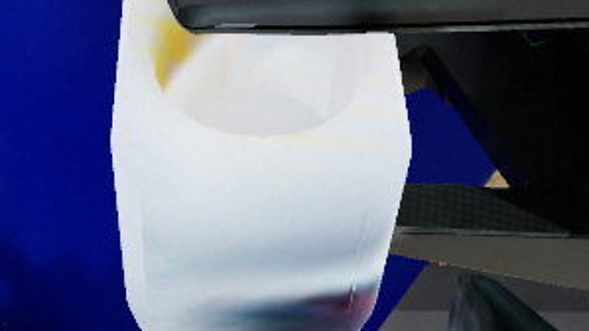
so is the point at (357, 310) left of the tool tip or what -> no
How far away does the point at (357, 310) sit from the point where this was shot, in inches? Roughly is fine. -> ~5in
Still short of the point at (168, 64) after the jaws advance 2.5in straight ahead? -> no
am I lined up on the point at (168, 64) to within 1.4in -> yes
